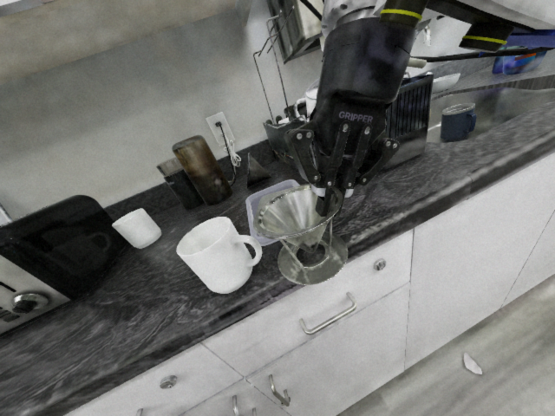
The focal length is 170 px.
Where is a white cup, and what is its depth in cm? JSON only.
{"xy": [205, 252], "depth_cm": 20.6}
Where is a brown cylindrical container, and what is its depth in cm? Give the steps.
Position in the image: (212, 190)
Edge pixels: (188, 144), (220, 202)
Span in pixels = sqrt((220 - 188)**2 + (202 - 144)**2) = 66 px
True span ~ 19.2 cm
Distance from the camera = focal length * true span / span in pixels = 170 * 19.2 / 66 = 49.5 cm
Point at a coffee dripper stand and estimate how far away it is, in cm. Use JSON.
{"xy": [329, 261], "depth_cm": 22.3}
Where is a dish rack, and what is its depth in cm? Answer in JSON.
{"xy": [276, 140], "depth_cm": 61.3}
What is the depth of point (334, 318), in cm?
29.5
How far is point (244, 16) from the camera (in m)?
0.527
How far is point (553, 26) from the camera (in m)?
0.092
